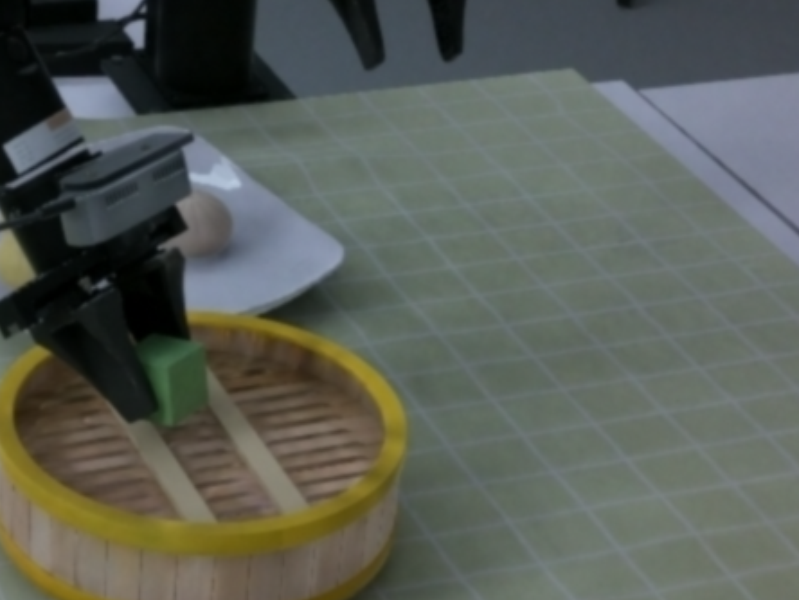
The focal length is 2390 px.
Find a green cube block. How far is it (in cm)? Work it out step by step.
Position in the image: (168, 372)
Edge pixels: (168, 337), (176, 423)
Size in pixels = √((176 − 168)² + (423 − 337)²) = 86 px
Real size ≈ 4.8 cm
Depth = focal length × real size / size in pixels = 2390 × 4.8 / 86 = 133.4 cm
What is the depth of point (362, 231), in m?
1.594
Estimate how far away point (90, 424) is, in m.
1.290
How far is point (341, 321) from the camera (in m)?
1.484
